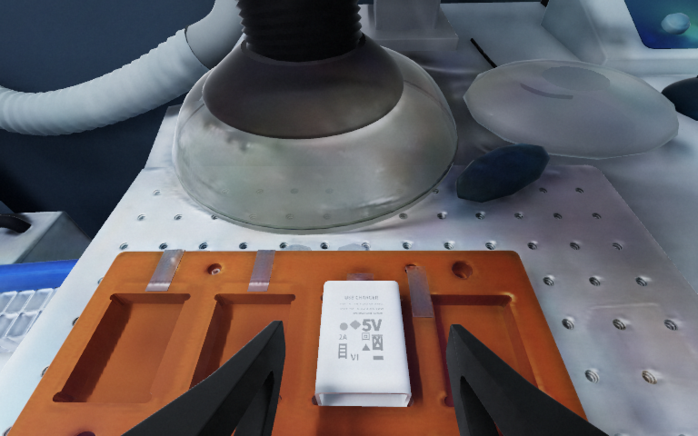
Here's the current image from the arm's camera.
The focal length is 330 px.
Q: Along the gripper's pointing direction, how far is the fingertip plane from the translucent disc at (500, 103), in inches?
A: ~8.5 in.
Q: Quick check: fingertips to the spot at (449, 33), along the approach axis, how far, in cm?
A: ~41.0 cm.
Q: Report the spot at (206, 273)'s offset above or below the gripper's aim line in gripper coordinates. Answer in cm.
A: Down 1.5 cm.
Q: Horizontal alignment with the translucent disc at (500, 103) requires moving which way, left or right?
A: Right.
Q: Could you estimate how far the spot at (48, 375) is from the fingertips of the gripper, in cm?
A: ~13.1 cm.
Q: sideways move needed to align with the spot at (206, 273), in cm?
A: Left 7.8 cm.
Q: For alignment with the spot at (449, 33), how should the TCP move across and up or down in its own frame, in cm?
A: Right 11.0 cm, then up 11.5 cm.
